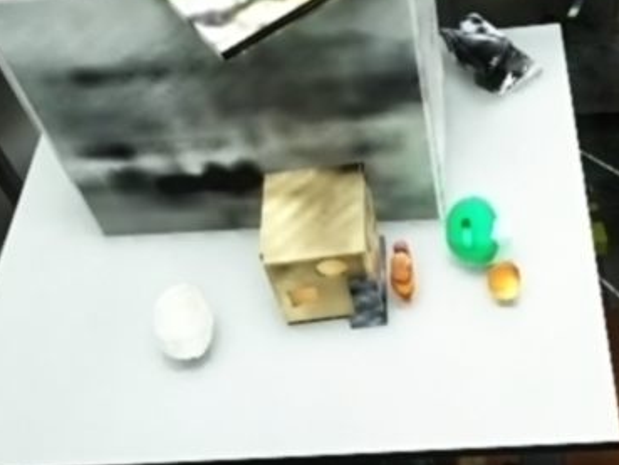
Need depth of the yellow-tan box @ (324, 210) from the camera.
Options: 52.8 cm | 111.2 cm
111.2 cm
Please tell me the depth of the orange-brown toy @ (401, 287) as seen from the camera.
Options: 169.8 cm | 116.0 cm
116.0 cm
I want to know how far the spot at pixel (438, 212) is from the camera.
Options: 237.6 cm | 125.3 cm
125.3 cm
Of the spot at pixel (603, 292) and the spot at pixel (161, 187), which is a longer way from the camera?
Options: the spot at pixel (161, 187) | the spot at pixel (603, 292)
the spot at pixel (603, 292)
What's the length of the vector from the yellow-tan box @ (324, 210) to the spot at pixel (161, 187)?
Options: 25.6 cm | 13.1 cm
25.6 cm
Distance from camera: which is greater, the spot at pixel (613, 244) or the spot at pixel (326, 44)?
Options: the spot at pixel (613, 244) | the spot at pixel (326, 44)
the spot at pixel (613, 244)
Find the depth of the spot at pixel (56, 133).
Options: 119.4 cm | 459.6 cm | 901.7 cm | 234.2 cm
119.4 cm
